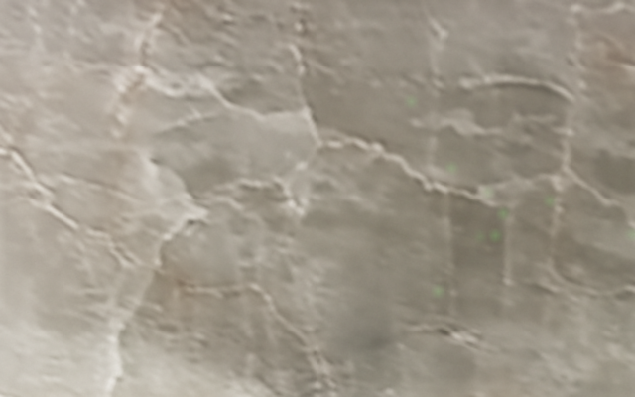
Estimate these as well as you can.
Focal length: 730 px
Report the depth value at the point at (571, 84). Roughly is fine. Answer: around 5 in
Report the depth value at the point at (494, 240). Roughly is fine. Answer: around 5 in
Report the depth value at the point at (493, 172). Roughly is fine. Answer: around 5 in
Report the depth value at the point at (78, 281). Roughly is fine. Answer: around 5 in
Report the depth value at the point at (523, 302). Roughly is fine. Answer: around 5 in
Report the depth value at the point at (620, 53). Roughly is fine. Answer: around 5 in
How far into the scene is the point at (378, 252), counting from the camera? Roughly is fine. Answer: around 5 in
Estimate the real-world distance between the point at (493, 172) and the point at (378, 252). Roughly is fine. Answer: around 1 in
